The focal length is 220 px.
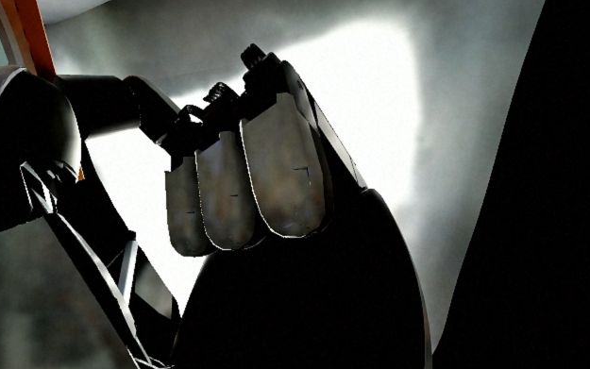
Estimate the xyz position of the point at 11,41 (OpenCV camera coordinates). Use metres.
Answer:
(-0.109, -0.055, 0.077)

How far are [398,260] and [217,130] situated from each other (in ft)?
0.214

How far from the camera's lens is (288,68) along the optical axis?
6.2 centimetres

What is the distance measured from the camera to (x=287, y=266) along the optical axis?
2.87 inches

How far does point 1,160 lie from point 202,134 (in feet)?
0.161

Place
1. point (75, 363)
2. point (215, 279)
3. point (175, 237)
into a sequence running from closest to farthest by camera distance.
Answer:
point (75, 363)
point (175, 237)
point (215, 279)

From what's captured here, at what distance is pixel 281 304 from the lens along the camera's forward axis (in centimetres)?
6.4

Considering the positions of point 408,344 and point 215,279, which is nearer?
point 408,344

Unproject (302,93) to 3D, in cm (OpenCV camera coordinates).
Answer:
(0.1, -2.5, 6.4)

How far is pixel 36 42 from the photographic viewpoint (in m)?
0.074

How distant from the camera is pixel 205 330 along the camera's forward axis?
71mm

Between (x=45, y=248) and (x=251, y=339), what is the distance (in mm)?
57

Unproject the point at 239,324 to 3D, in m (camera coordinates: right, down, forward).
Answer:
(-0.018, 0.045, 0.067)

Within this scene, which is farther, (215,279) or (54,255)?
(215,279)

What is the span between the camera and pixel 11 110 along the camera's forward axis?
54 millimetres

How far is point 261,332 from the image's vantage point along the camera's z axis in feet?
0.200

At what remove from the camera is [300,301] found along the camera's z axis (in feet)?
0.200

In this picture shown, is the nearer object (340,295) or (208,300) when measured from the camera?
(340,295)

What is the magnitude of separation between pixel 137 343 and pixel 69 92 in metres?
0.088

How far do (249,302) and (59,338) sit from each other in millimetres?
47

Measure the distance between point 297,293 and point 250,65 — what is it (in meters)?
0.069

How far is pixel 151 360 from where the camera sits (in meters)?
0.070

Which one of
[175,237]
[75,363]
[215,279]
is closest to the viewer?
[75,363]
